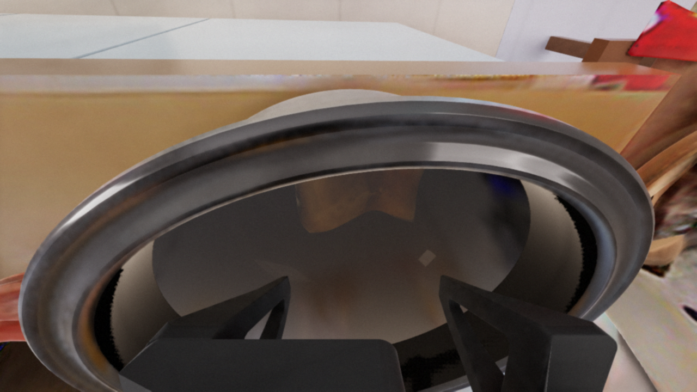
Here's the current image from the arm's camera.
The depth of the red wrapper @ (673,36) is 197 mm.
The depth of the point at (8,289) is 176 mm.
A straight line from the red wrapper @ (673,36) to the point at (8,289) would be 524 mm long.
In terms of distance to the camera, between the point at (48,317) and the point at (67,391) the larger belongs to the point at (67,391).
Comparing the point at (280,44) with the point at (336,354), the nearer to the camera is the point at (336,354).
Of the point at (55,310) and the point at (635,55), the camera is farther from the point at (635,55).
